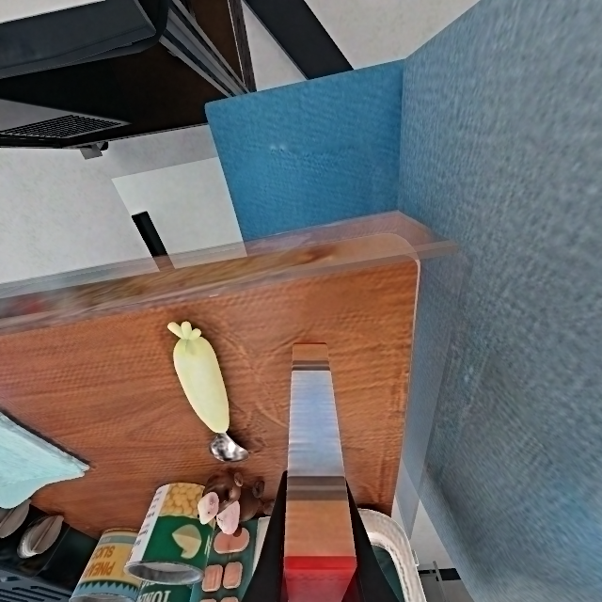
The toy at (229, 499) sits 208 millimetres from the camera.
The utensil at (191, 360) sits 127 millimetres from the camera.
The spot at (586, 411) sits 128 millimetres from the camera.
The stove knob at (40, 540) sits 248 millimetres from the camera.
